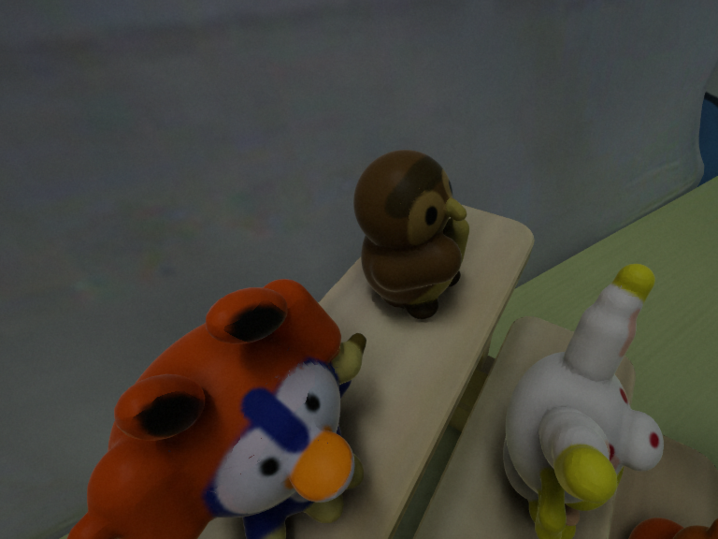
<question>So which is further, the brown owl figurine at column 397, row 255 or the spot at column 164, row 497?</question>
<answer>The brown owl figurine at column 397, row 255.</answer>
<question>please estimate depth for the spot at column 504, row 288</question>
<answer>Roughly 102 millimeters.</answer>
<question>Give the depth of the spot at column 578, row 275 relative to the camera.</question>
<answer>Roughly 275 millimeters.</answer>
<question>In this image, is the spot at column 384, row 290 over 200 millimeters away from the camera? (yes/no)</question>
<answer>No.</answer>
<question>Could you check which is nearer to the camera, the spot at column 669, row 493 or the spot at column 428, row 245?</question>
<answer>The spot at column 428, row 245.</answer>
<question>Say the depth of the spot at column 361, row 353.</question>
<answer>Roughly 69 millimeters.</answer>
